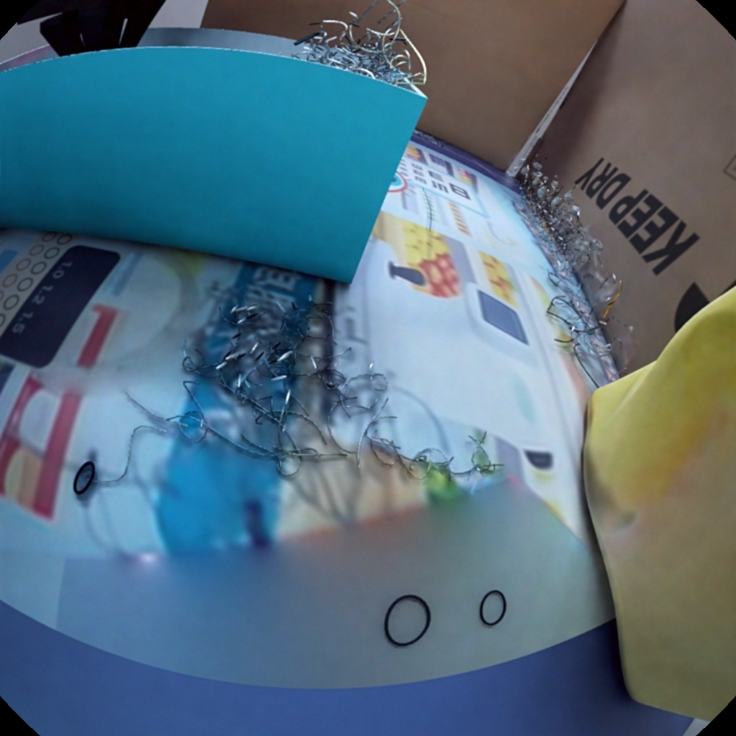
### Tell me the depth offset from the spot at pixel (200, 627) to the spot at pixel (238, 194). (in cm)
about 5.8 cm

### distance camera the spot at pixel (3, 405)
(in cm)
about 7.6 cm

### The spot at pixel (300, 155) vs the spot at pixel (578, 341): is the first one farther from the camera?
no

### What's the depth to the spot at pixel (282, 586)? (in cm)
about 8.9 cm

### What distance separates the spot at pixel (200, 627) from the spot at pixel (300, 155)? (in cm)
about 17.1 cm

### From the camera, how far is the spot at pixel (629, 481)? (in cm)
about 11.9 cm

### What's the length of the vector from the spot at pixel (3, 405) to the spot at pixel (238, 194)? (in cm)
about 13.4 cm

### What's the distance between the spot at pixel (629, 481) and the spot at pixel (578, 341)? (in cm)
about 16.9 cm

